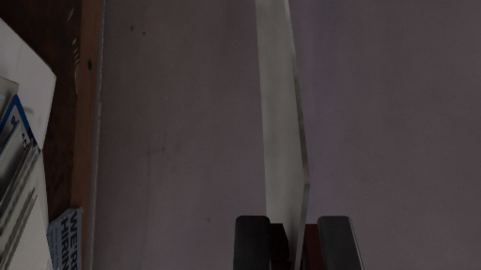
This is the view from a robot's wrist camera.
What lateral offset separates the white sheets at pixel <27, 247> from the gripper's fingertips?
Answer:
Left: 11.9 centimetres.
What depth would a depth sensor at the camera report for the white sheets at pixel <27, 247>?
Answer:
28.9 centimetres.
